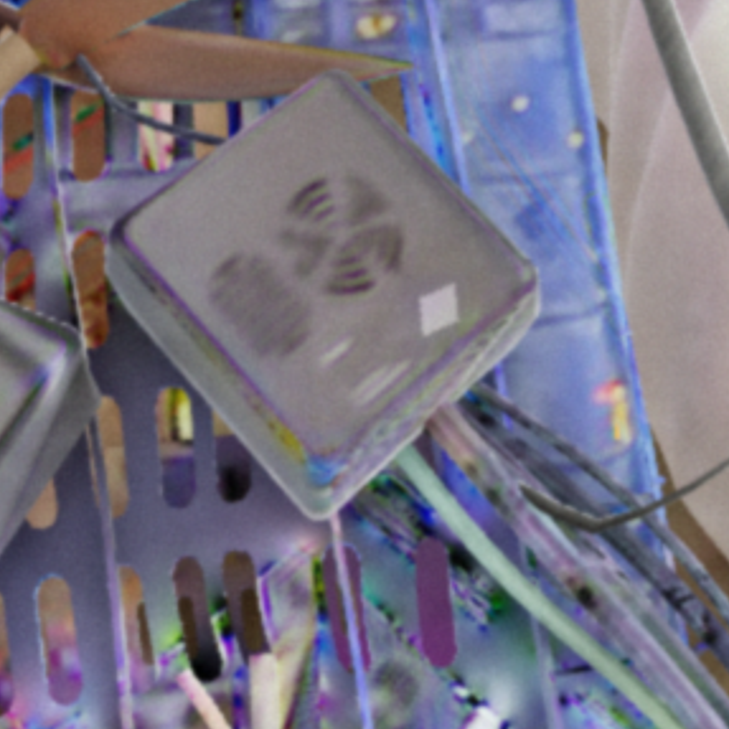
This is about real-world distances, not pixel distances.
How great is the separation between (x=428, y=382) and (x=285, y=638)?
7.9 cm

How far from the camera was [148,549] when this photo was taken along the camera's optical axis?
440 millimetres

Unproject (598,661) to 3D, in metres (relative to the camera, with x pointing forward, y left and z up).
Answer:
(0.419, -0.058, -0.074)

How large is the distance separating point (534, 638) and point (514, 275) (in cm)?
9.5

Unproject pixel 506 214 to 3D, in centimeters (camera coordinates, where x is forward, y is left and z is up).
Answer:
(47.5, -3.9, 4.1)

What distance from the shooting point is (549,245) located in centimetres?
47.3

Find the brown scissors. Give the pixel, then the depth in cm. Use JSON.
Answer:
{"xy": [110, 39], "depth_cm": 47.2}

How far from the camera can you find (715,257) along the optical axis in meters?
0.625

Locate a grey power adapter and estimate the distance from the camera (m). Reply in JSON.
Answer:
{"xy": [387, 267], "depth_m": 0.410}

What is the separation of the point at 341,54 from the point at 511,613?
0.157 meters

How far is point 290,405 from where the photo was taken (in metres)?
0.397

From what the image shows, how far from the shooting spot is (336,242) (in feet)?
1.349

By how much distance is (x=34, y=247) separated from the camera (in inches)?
18.46

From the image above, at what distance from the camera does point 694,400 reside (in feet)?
2.310

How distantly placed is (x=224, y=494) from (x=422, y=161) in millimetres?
489

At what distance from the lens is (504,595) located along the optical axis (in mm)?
439
